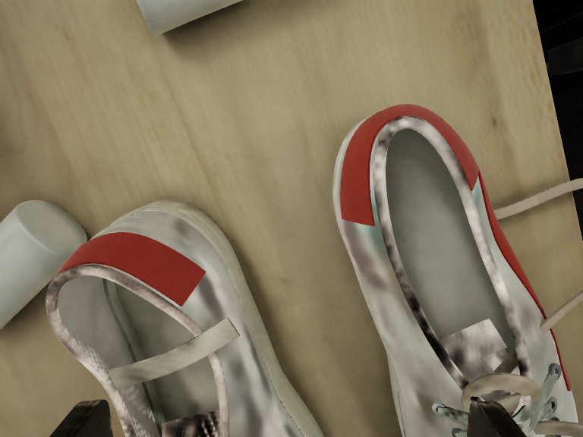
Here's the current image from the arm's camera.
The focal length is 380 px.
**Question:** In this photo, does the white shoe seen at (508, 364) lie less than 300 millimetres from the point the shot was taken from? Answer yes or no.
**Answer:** yes

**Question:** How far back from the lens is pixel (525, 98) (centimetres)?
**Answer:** 18.1 centimetres from the camera.

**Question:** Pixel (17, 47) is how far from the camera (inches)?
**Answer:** The camera is 7.3 inches from pixel (17, 47).

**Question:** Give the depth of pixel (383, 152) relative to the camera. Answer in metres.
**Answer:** About 0.112 metres.

